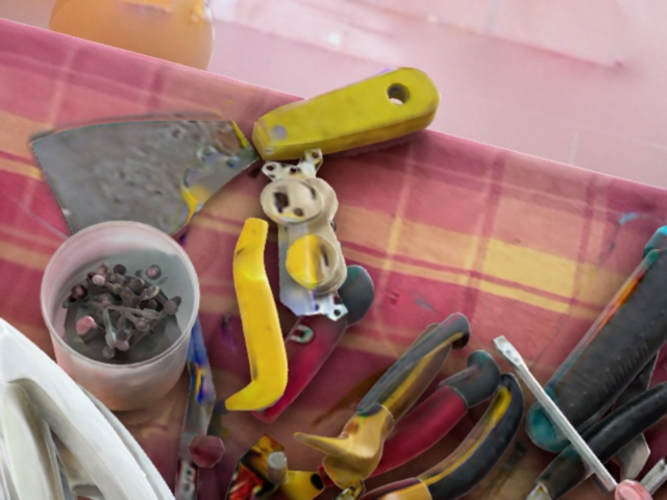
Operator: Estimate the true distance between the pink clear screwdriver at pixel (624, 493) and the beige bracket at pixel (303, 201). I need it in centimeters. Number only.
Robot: 20.6
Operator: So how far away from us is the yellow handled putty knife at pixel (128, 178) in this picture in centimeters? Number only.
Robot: 97.9
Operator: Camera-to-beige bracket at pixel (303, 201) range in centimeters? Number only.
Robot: 96.7
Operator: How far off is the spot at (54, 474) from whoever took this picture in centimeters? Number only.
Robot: 80.6
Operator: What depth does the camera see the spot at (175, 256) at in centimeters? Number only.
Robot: 89.7
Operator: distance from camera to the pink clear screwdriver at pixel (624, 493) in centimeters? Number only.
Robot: 89.6
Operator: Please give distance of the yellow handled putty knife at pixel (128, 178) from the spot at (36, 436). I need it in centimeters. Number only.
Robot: 21.0
